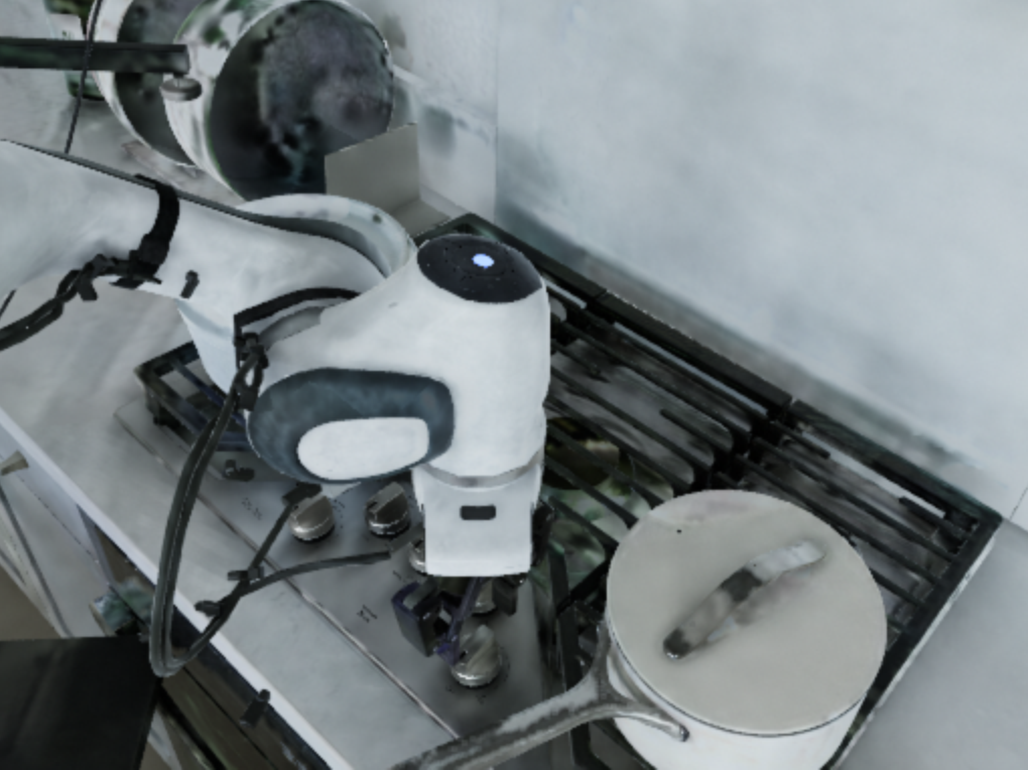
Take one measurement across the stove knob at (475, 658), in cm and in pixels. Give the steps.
True size ≈ 4.4 cm
Edges: (464, 635), (487, 682)
Size in pixels = √((487 − 464)² + (682 − 635)²) = 52 px
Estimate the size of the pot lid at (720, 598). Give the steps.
True size ≈ 20.0 cm
Edges: (617, 547), (874, 676)
Size in pixels = √((874 − 617)² + (676 − 547)²) = 288 px
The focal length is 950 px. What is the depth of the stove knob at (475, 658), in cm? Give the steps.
Distance = focal length × true size / size in pixels = 950 × 4.4 / 52 = 80.4 cm
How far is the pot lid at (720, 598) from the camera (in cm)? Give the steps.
Distance = focal length × true size / size in pixels = 950 × 20.0 / 288 = 66.0 cm
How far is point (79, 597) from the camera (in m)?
1.41
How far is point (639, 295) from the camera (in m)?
1.22
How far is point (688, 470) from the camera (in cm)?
103.5
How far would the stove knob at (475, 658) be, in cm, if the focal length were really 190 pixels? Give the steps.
Distance = focal length × true size / size in pixels = 190 × 4.4 / 52 = 16.1 cm
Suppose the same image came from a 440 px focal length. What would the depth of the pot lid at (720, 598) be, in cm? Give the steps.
Distance = focal length × true size / size in pixels = 440 × 20.0 / 288 = 30.6 cm
